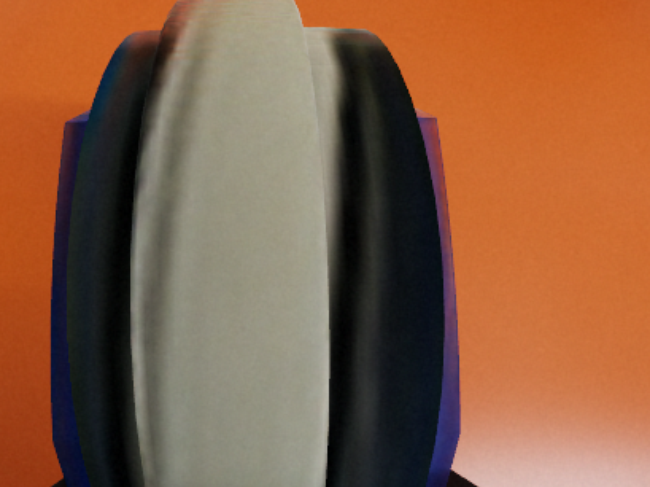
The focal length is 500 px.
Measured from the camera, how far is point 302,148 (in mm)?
32

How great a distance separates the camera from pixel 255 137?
3.2 centimetres

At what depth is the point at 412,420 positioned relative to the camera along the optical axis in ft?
0.116

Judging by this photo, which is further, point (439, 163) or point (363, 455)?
point (439, 163)

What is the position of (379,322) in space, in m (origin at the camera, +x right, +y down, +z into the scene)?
(0.004, 0.005, 0.035)

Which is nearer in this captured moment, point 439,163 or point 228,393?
point 228,393

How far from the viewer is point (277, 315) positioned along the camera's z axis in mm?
30

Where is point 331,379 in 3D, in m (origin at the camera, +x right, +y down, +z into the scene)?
(0.001, 0.010, 0.034)

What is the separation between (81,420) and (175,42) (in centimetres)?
3.0

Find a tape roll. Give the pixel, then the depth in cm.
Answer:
[264,123], 3.3 cm

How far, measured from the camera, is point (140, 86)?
3.9 cm

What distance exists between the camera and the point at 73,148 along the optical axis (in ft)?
0.211

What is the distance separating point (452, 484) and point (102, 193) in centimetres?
7.6

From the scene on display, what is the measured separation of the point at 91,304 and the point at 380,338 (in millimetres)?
20

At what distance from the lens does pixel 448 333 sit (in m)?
0.067

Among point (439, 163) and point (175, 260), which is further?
point (439, 163)

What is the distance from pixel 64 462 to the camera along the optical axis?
2.29 inches
